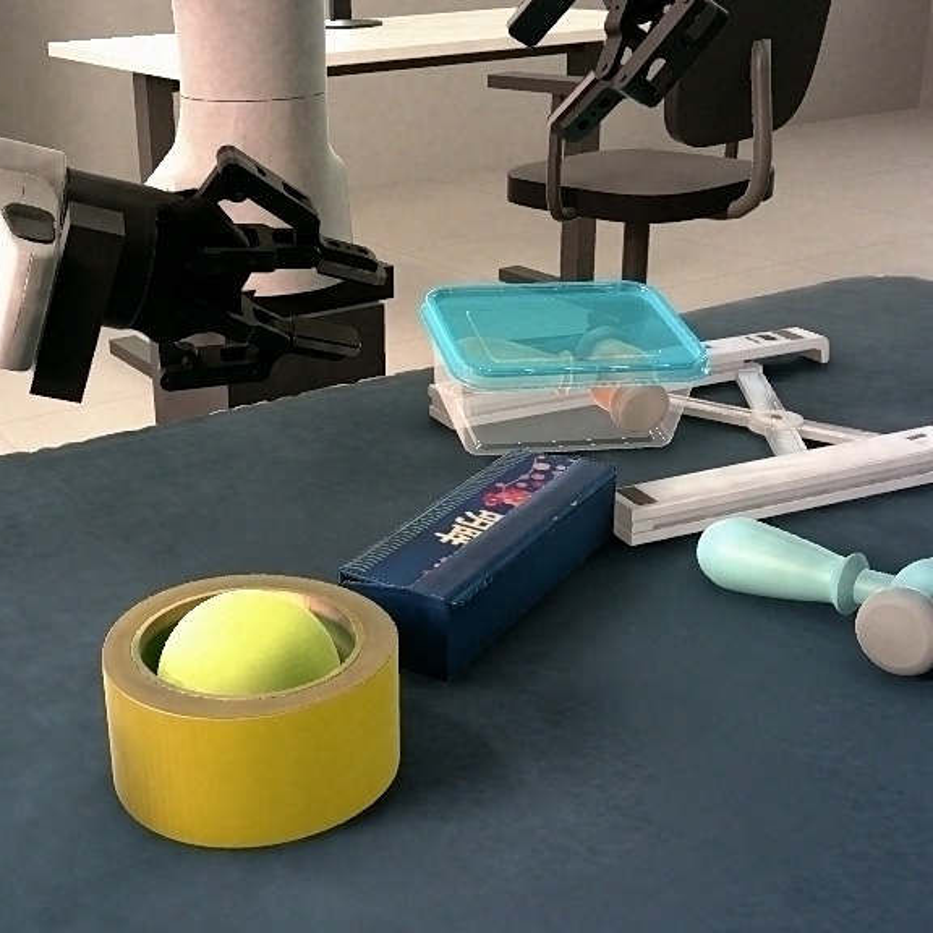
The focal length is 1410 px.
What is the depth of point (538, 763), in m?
0.500
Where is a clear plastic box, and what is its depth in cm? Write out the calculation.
Location: (535, 410)
Edges: (440, 395), (673, 431)
Size in the image = sqrt((673 - 440)^2 + (431 - 395)^2) = 236 px
Real size ≈ 12.9 cm
Depth = focal length * real size / size in the image = 1410 * 12.9 / 236 = 77.1 cm
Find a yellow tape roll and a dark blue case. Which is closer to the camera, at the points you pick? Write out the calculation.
Yellow tape roll: pixel (266, 747), depth ≈ 44.7 cm
Dark blue case: pixel (460, 585), depth ≈ 55.3 cm
Comparison: 44.7 < 55.3
Closer: yellow tape roll
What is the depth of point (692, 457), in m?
0.769
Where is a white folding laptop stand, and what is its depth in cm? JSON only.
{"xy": [792, 467], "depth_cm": 70.0}
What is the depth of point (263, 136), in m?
1.020
